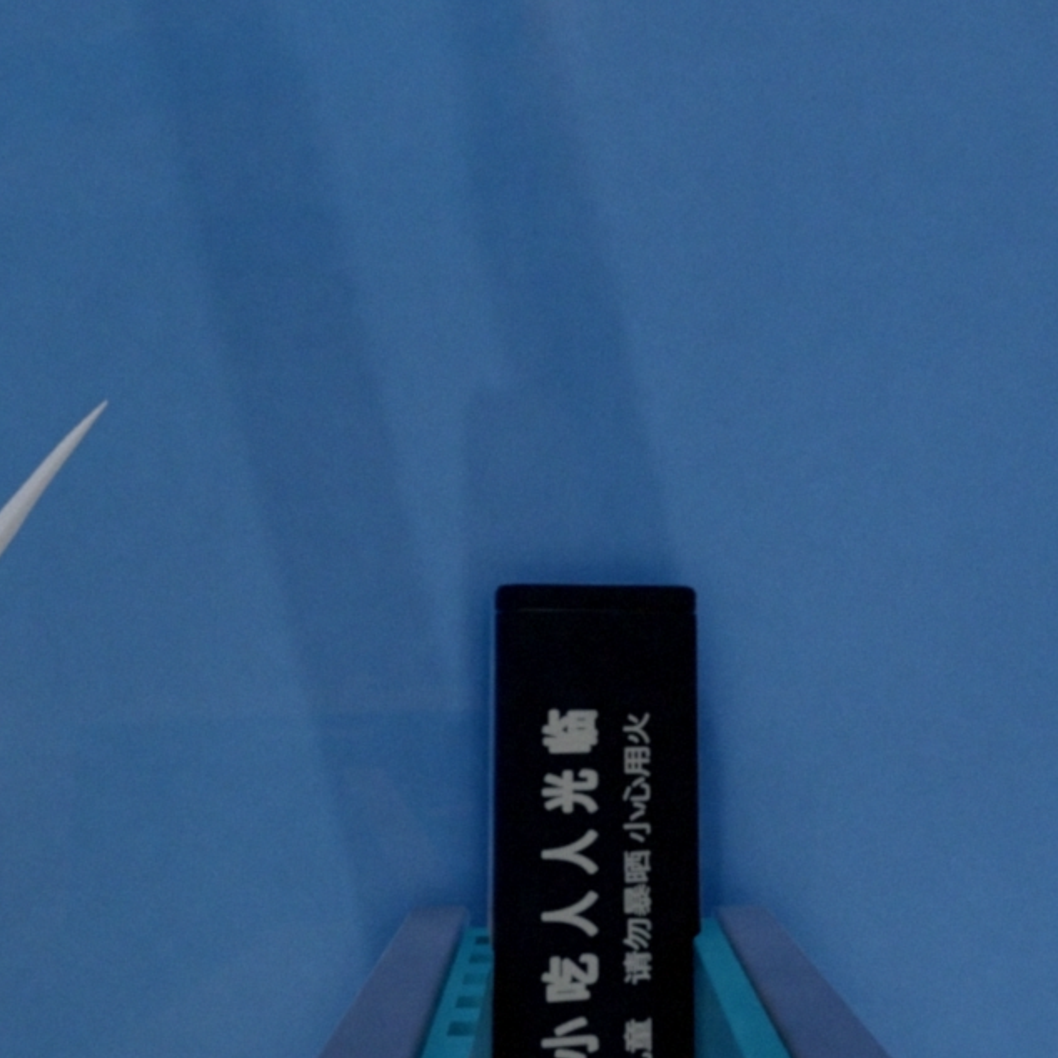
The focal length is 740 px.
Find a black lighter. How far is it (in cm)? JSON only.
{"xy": [566, 805], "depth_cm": 6.8}
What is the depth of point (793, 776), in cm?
8.5
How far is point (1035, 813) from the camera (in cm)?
9.0
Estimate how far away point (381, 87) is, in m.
0.083
